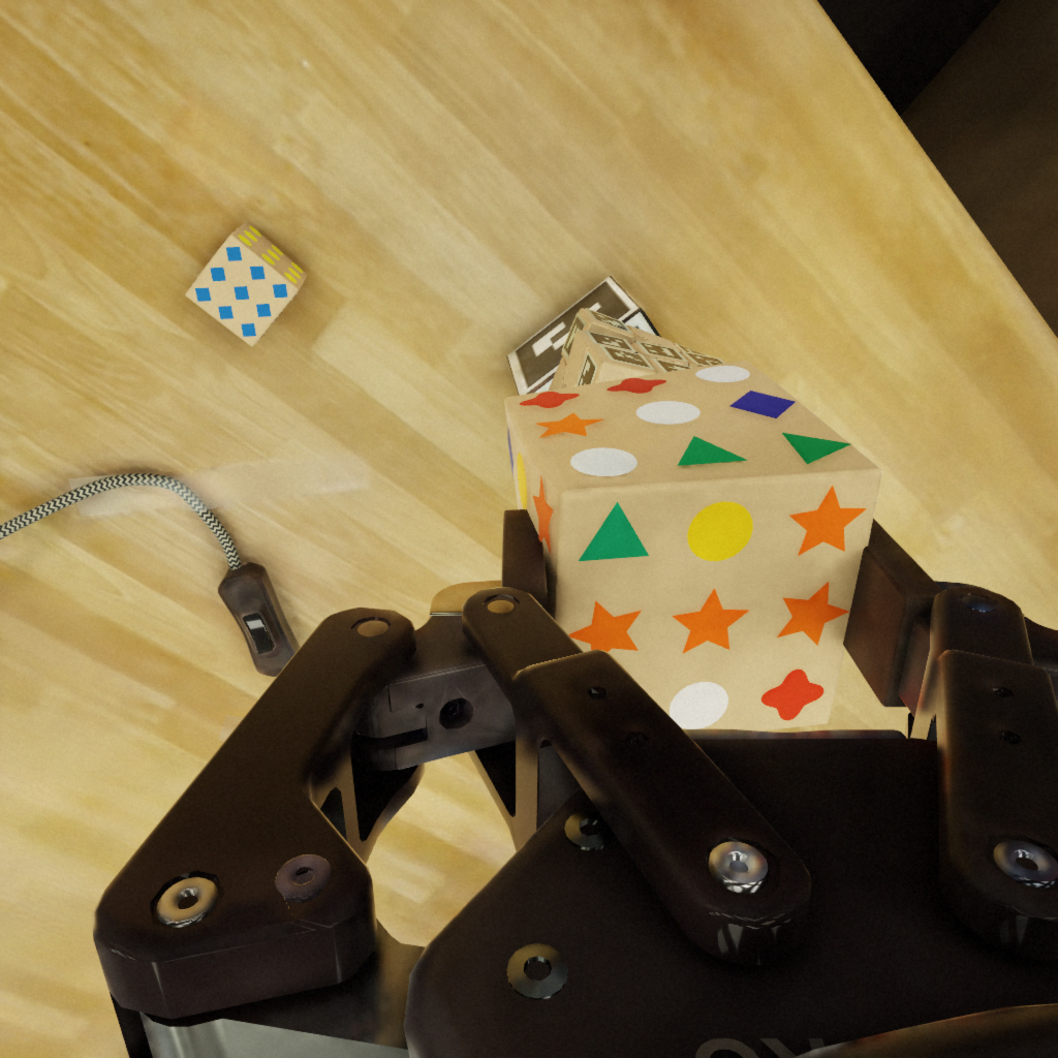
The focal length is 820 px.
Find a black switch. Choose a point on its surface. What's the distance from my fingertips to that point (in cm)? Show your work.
Where the fingertips would meet: at (677, 544), depth ≈ 17.1 cm
Black switch: at (248, 579), depth ≈ 37.9 cm
Forward = object depth - fingertip depth = 37.9 - 17.1 = 20.8 cm
Right of the fingertips ≈ -16.1 cm
Down from the fingertips ≈ 2.0 cm
Total distance = √(forward² + right² + down²) = √(20.8² + (-16.1)² + 2.0²) = 26.4 cm
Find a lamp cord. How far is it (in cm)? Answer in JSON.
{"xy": [75, 493], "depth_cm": 35.2}
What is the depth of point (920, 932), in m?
0.073
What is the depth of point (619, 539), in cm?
13.8
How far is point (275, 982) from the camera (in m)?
0.072
